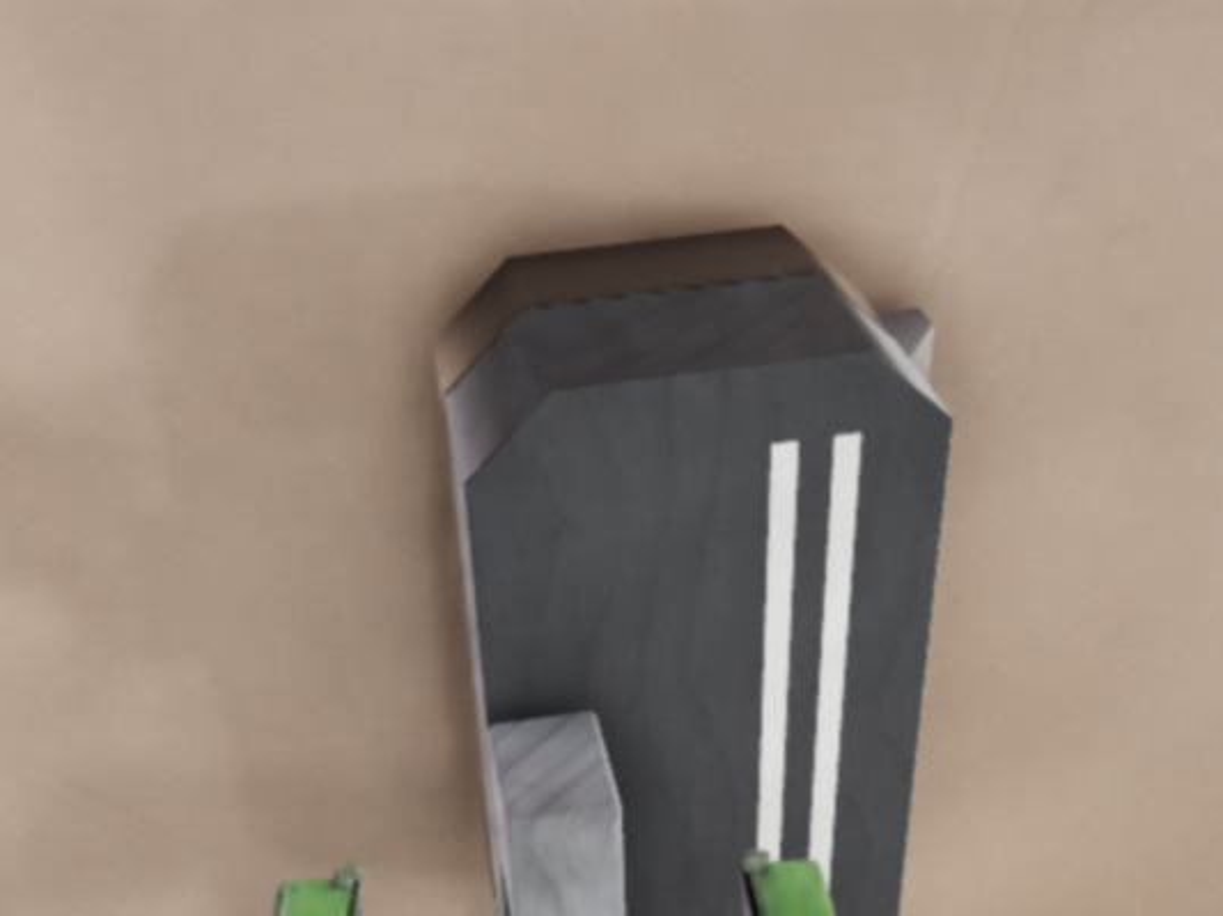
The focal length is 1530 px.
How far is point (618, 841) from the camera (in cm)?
17.2
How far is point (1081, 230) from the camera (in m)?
0.20
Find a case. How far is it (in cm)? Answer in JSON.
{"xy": [655, 568], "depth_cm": 17.2}
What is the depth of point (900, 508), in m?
0.17
